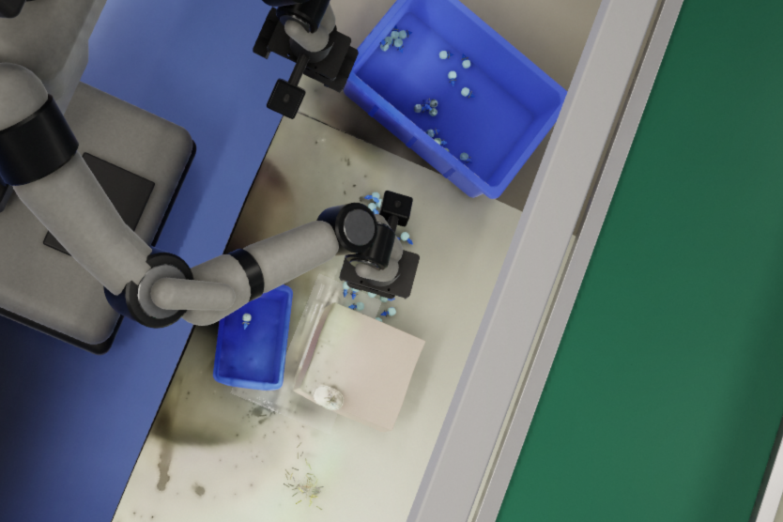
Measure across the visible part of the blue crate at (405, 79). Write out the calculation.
Actual size ~ 30.1 cm
Edges: (375, 25), (531, 154)
Apparent size = sqrt((531 - 375)**2 + (154 - 25)**2) = 202 px
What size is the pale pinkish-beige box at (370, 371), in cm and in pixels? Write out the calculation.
Actual size ~ 15.8 cm
Edges: (308, 347), (408, 387)
Apparent size = sqrt((408 - 308)**2 + (387 - 347)**2) = 108 px
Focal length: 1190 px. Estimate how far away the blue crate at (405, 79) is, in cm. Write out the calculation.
Distance from the camera = focal length * actual size / apparent size = 1190 * 30.1 / 202 = 177.3 cm
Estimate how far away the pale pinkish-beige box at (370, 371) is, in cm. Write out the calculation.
Distance from the camera = focal length * actual size / apparent size = 1190 * 15.8 / 108 = 174.1 cm
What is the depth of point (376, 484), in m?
1.782
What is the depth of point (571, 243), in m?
1.888
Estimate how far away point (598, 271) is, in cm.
189.6
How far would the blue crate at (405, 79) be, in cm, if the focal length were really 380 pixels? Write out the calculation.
Distance from the camera = focal length * actual size / apparent size = 380 * 30.1 / 202 = 56.6 cm
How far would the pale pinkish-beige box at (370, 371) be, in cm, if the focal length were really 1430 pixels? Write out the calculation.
Distance from the camera = focal length * actual size / apparent size = 1430 * 15.8 / 108 = 209.2 cm
